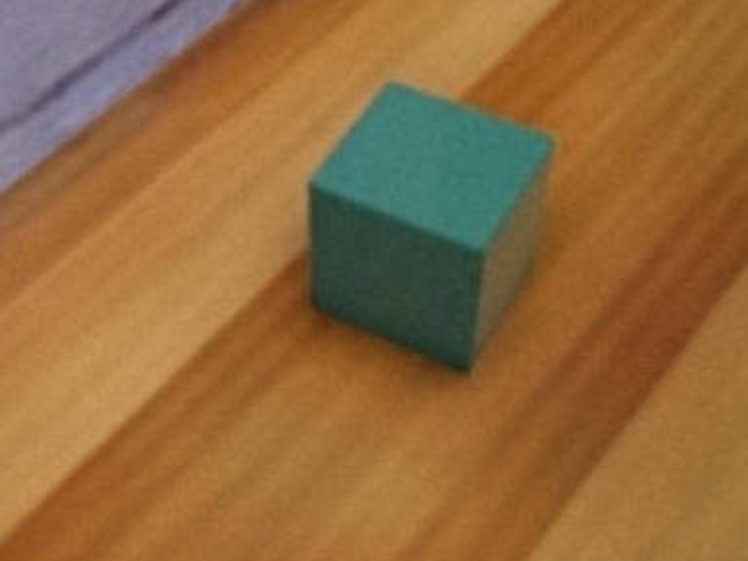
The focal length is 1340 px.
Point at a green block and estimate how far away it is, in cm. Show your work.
Pixel: (468, 186)
Edges: (373, 334), (471, 107)
Apparent span = √((471 - 373)² + (334 - 107)²) = 247 px
Physical span ≈ 3.9 cm
Distance from the camera = focal length · physical span / apparent span = 1340 · 3.9 / 247 = 21.2 cm
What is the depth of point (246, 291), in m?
0.223
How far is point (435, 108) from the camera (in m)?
0.206
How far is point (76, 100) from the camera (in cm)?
24.7
